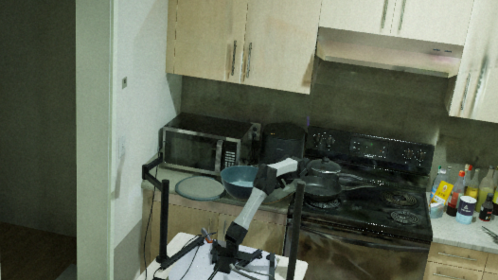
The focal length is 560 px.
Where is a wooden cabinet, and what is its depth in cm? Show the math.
Location: (289, 25)
Opposite edges: (247, 14), (318, 23)
Apparent span = √((318 − 247)² + (23 − 14)²) = 72 px
True span ≈ 40.2 cm
Distance from the camera = focal length × true span ÷ apparent span = 560 × 40.2 ÷ 72 = 312.7 cm
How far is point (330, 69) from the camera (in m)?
3.428
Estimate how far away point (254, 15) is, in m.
3.119
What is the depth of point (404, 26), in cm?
297.9
